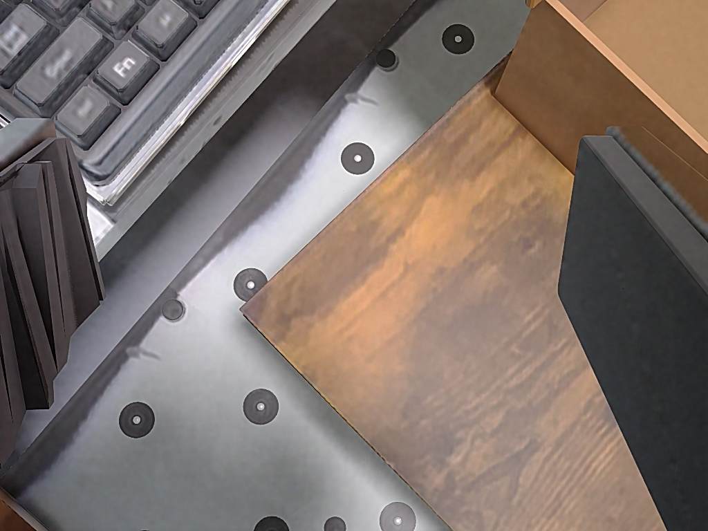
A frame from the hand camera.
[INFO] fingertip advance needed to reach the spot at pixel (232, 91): 282mm
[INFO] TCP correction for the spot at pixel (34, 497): left by 174mm; down by 284mm
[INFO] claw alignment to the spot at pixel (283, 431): left by 37mm; down by 256mm
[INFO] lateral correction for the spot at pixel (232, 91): left
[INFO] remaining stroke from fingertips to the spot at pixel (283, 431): 278mm
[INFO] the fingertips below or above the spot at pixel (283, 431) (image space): above
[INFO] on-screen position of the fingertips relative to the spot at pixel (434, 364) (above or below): above
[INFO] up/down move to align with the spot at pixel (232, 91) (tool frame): down by 63mm
